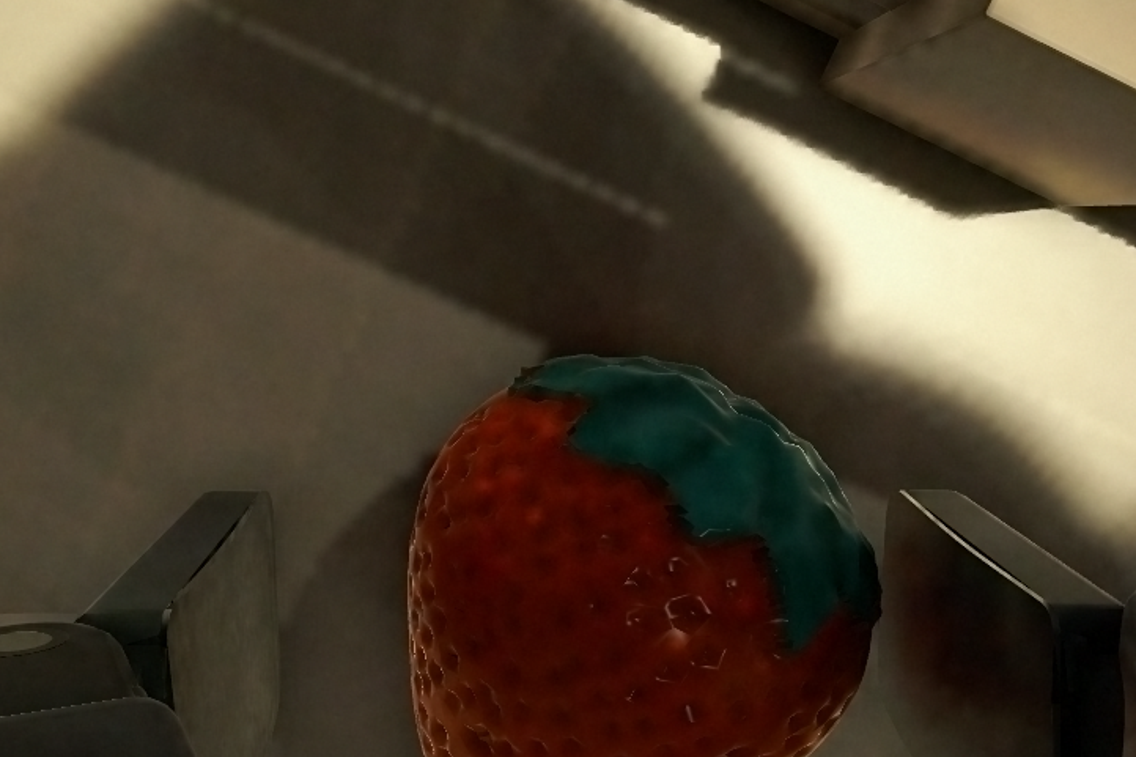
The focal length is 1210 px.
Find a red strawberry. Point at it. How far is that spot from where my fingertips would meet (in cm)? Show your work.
Where the fingertips would meet: pixel (577, 580), depth: about 12.3 cm
Red strawberry: pixel (678, 583), depth: about 9.7 cm
Ahead = object depth - fingertip depth = 9.7 - 12.3 = -2.6 cm
Right of the fingertips: about 0.7 cm
Down from the fingertips: about -0.3 cm
Straight-line distance = sqrt(ahead^2 + right^2 + down^2) = sqrt((-2.6)^2 + 0.7^2 + (-0.3)^2) = 2.7 cm
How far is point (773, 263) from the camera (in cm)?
13.4
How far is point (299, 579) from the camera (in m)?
0.141
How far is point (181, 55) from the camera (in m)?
0.131
